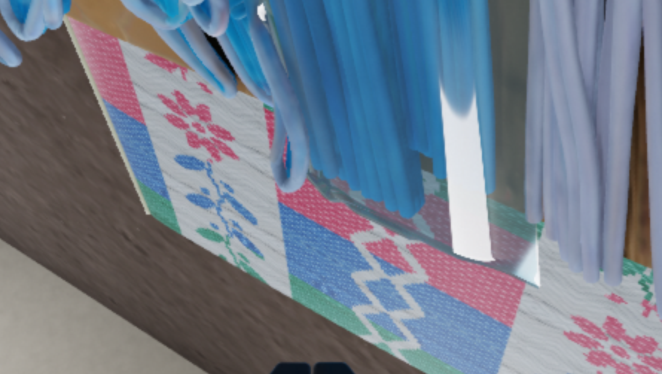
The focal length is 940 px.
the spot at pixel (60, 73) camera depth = 1824 mm
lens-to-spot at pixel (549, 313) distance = 928 mm
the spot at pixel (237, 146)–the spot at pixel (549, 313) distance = 379 mm
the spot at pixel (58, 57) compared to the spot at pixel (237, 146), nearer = the spot at pixel (237, 146)
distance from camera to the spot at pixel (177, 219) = 1334 mm
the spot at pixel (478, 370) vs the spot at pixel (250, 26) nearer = the spot at pixel (250, 26)
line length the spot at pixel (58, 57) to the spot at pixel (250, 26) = 1546 mm
